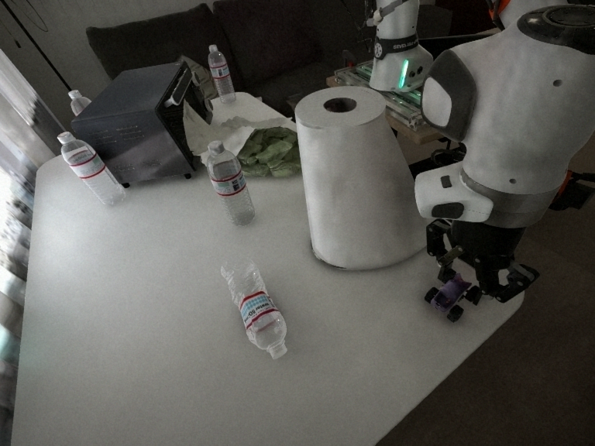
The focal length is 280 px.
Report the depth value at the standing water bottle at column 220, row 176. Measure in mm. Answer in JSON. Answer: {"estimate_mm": 523}
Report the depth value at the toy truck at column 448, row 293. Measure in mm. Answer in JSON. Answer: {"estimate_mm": 411}
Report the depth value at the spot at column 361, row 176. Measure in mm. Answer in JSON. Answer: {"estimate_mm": 367}
